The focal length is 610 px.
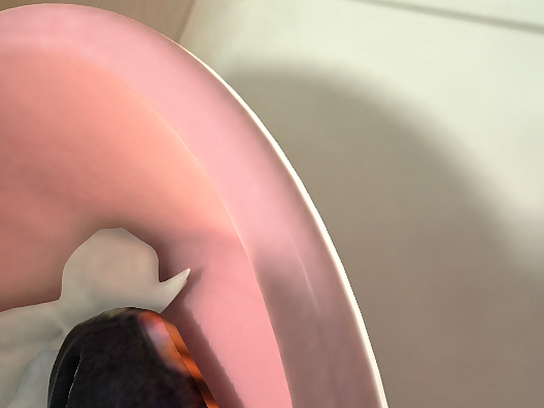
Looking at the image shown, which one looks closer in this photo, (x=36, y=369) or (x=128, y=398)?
(x=128, y=398)

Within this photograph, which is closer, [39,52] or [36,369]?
[39,52]

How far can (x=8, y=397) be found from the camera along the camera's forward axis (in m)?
0.305

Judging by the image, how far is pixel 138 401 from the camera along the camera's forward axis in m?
0.235

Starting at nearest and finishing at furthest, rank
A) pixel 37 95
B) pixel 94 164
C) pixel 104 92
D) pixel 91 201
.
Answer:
pixel 104 92 → pixel 37 95 → pixel 94 164 → pixel 91 201

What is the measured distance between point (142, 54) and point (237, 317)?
14.4 cm

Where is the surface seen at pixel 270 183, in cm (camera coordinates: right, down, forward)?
(0.0, -0.4, 12.1)

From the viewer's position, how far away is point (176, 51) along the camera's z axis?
0.483 ft

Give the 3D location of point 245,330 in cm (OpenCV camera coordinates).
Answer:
(-1.1, 5.4, 26.1)

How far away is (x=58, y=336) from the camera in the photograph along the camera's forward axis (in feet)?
0.999

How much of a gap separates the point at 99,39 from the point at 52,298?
0.189 metres

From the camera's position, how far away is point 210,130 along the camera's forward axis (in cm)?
13.1

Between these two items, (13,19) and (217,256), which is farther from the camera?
(217,256)

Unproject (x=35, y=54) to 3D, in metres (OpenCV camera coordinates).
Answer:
(-0.072, -0.046, 0.190)

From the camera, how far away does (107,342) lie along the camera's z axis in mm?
254

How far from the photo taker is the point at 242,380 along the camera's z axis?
0.257 meters

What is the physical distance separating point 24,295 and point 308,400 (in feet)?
0.793

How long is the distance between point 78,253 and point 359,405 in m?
0.201

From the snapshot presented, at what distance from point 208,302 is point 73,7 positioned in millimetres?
145

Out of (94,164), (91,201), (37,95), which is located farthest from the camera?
(91,201)

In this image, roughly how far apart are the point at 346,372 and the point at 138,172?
159 mm

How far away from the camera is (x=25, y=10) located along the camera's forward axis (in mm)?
189

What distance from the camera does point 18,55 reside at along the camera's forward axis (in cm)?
19.6
